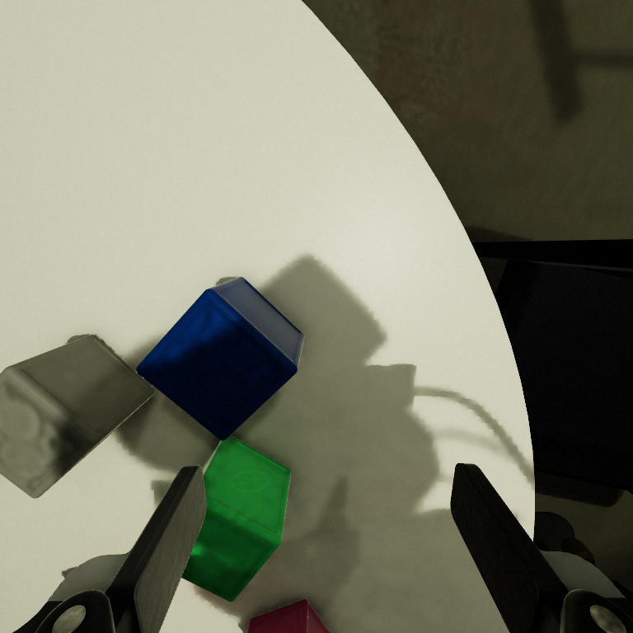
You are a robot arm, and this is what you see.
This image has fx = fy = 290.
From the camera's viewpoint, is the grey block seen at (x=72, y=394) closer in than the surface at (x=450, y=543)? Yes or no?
yes

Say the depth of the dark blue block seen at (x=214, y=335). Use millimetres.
124

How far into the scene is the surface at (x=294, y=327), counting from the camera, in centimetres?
17.2

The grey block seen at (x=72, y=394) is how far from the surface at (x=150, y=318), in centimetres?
5.4

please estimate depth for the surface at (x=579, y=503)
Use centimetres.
105.3

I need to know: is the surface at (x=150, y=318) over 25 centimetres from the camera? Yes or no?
no

